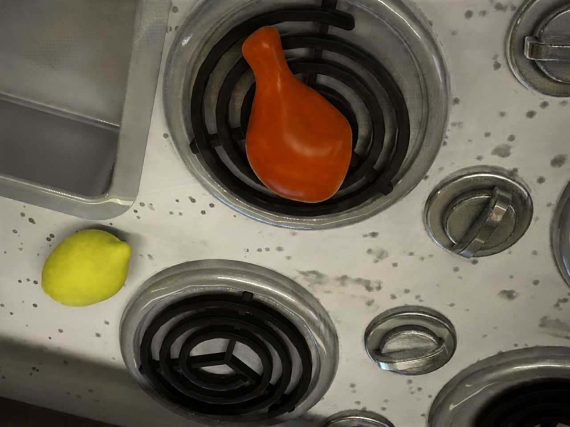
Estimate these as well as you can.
1. Can you measure the yellow lemon at (78, 282) to the hob knob at (482, 230)?
(A) 14in
(B) 8in
(B)
2. Along the viewing direction, how far away is the orange drumstick toy at (304, 132)?
(A) 6in
(B) 11in
(C) 3in
(B)
3. How far off is point (525, 78) from whoever took this picture?
(A) 18in
(B) 11in
(B)
